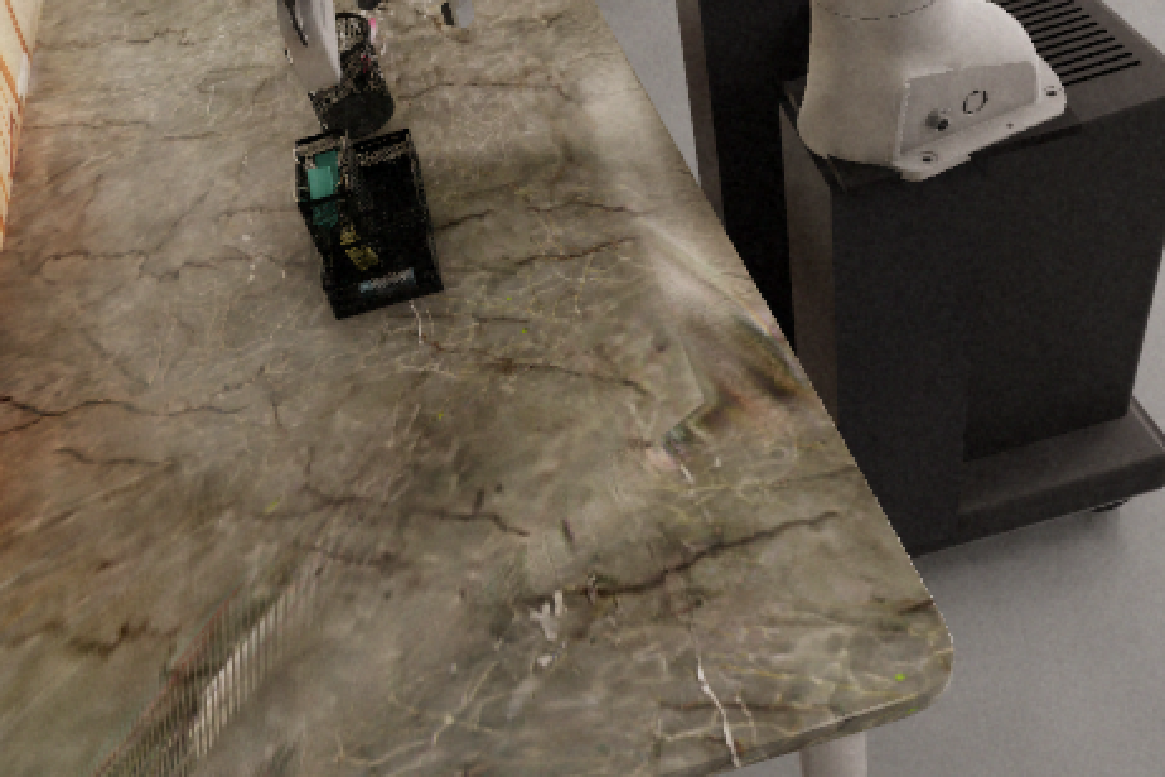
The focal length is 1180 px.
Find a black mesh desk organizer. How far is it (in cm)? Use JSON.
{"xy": [402, 230], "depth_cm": 106.1}
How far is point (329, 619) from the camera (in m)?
0.840
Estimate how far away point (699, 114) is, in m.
1.593
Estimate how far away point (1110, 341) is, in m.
1.378
